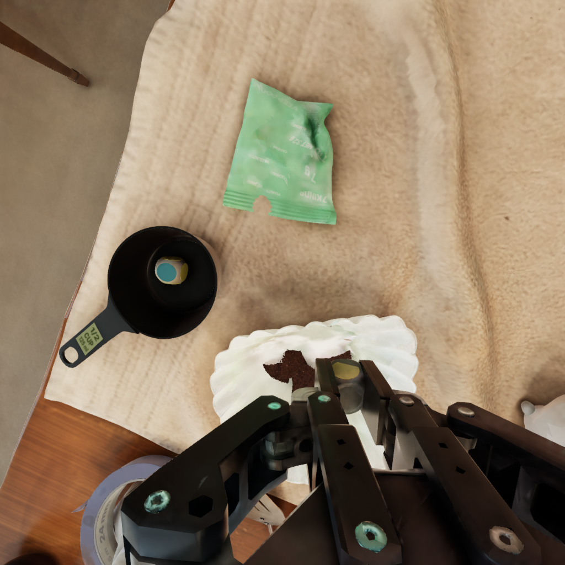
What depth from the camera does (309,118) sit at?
236 millimetres

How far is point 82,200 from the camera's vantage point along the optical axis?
3.442 feet

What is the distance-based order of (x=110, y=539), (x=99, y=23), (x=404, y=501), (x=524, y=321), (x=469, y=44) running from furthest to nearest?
(x=99, y=23)
(x=110, y=539)
(x=524, y=321)
(x=469, y=44)
(x=404, y=501)

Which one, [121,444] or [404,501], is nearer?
[404,501]

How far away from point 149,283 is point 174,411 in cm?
12.5

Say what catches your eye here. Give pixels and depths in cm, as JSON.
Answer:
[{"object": "coloured die", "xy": [165, 270], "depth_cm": 25.2}, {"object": "black measuring cup", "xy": [200, 288], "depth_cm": 27.4}, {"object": "chair", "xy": [33, 53], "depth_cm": 76.5}, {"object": "green packet", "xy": [288, 164], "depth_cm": 23.1}]

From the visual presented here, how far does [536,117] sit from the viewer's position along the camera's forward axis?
9.29 inches

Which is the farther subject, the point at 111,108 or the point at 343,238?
the point at 111,108

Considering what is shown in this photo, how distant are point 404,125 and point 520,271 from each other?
0.151m

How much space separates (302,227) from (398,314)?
111 millimetres

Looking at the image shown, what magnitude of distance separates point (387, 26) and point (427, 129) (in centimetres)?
7.5

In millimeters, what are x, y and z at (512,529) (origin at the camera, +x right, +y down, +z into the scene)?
(45, 48, 63)

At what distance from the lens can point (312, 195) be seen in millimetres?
247

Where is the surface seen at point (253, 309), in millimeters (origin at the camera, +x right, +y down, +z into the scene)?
(-25, 24, 279)

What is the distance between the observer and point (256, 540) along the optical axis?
0.346 m

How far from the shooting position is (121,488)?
306 mm

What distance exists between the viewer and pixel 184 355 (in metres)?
0.288

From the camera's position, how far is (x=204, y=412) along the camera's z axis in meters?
0.295
